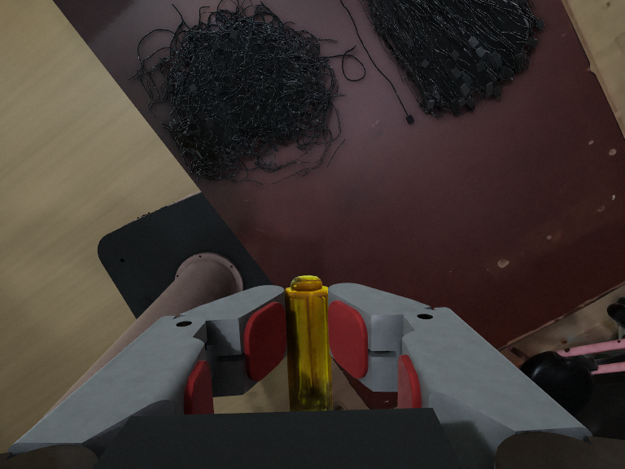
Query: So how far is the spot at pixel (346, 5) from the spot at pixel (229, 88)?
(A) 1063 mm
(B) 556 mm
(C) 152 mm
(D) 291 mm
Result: (C) 152 mm
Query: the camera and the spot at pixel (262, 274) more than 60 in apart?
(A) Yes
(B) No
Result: (B) No
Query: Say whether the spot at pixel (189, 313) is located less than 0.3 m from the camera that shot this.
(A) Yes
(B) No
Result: (A) Yes
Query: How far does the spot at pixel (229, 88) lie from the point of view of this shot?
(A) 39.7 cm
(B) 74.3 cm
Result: (A) 39.7 cm
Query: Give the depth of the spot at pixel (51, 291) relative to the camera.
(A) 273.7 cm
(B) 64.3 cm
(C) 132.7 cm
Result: (C) 132.7 cm
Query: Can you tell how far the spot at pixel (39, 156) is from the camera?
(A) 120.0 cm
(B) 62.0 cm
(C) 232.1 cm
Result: (A) 120.0 cm
